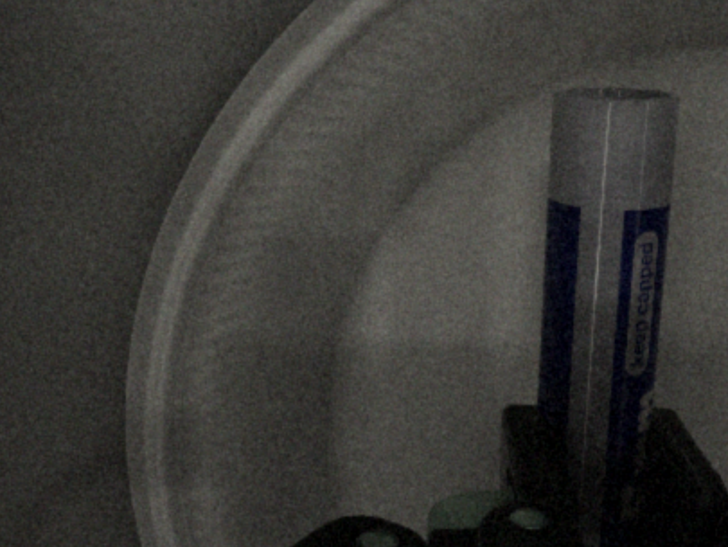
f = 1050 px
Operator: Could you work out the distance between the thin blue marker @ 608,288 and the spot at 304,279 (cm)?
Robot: 7.1 centimetres
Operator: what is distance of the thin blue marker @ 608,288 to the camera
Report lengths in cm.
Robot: 14.8 centimetres
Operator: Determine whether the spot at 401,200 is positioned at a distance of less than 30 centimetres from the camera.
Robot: Yes
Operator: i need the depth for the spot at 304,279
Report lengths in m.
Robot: 0.203 metres
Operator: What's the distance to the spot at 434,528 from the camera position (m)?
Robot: 0.134 metres
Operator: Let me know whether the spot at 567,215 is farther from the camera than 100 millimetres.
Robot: Yes
